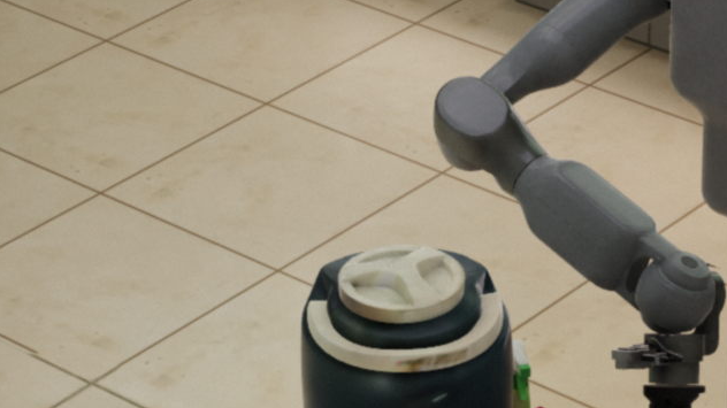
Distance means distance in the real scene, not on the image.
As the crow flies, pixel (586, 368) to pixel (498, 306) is 7 feet.
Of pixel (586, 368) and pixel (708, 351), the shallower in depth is pixel (708, 351).
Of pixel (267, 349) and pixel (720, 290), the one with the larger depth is pixel (267, 349).
